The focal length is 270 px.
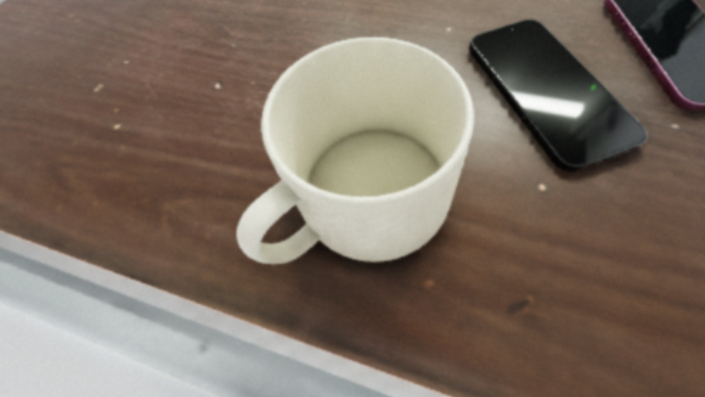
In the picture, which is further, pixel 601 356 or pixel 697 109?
pixel 697 109

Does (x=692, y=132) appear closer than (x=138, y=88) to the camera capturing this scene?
Yes

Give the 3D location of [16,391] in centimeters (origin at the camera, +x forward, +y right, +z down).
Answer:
(12.8, -13.2, 7.6)

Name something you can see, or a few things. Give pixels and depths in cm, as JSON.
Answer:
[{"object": "pink-framed phone", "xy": [695, 45], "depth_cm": 19.0}, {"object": "cream mug", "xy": [337, 132], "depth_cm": 19.4}, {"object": "black phone", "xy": [595, 118], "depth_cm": 17.8}]

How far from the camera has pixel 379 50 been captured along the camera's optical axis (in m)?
0.133

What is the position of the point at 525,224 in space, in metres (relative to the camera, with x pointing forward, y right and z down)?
(0.166, 0.116, 0.016)

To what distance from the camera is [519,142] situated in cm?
18.9

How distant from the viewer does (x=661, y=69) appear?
18.8cm

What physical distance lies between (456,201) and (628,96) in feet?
0.578

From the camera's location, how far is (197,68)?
0.868ft

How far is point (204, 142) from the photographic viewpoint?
22.7 cm

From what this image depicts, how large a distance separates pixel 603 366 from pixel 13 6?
2.112 ft

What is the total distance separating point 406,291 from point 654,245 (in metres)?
0.158

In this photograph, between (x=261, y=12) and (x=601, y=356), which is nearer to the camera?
(x=601, y=356)

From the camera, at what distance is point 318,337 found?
6.31 inches

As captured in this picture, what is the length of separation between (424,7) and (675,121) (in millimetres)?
239

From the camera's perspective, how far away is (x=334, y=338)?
15.9cm

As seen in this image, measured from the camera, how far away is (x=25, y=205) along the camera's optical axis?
0.225 metres
